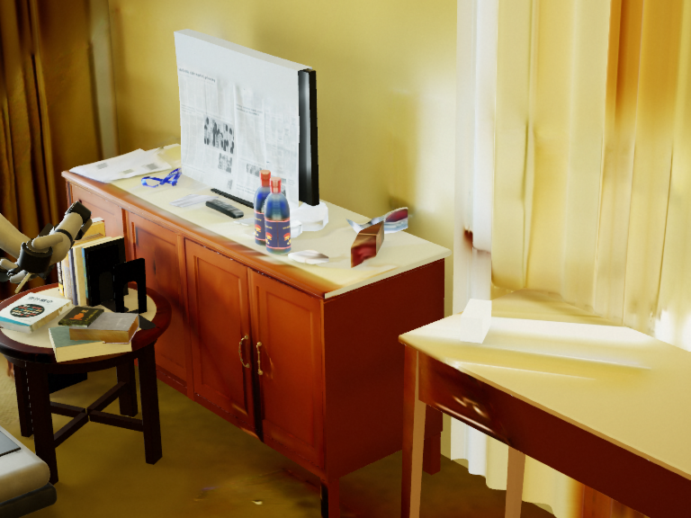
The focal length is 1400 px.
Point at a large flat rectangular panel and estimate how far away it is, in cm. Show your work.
Location: (228, 77)
Endpoints: (228, 194), (243, 45)
Size in pixels = √((243 - 228)² + (194 - 45)²) = 150 px
Physical size ≈ 51.9 cm
Distance = focal length · physical size / size in pixels = 1400 · 51.9 / 150 = 484.4 cm
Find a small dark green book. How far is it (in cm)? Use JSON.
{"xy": [78, 319], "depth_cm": 439.8}
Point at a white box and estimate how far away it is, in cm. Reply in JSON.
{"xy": [478, 317], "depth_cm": 374.4}
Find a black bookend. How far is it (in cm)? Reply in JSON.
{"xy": [132, 272], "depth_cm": 456.6}
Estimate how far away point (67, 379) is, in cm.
525.0
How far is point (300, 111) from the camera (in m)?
4.471
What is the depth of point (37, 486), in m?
4.357
